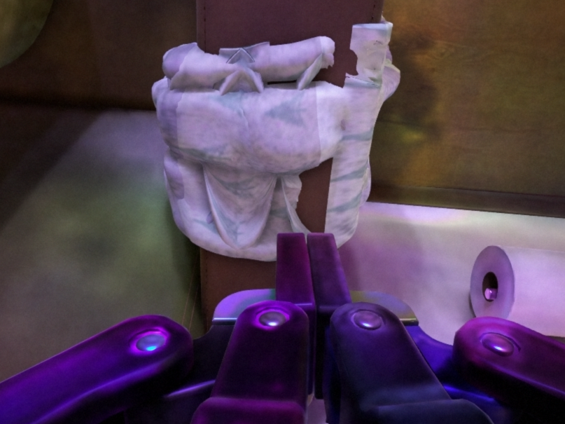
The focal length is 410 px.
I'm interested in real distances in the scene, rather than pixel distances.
Distance, the spot at pixel (458, 102) to the spot at pixel (557, 18)? They're about 240mm apart.
farther from camera: the spot at pixel (94, 328) or the spot at pixel (486, 333)? Farther: the spot at pixel (94, 328)
Need depth of the spot at pixel (341, 109) from the camera. 238mm or so.
how far away is the spot at pixel (341, 109) from the spot at pixel (486, 333) About 191mm apart.
Which is nearer in depth, the spot at pixel (107, 29) or the spot at pixel (464, 126)? It looks like the spot at pixel (107, 29) is nearer.
Tell me the distance from the viewpoint to the spot at pixel (557, 18). 851mm from the camera.
Work out how far the spot at pixel (458, 102) is from the camera's viewpoint. Somewhere near 933mm.
Checking: how far is the spot at pixel (464, 126) from the spot at pixel (107, 29)? Just about 802mm.
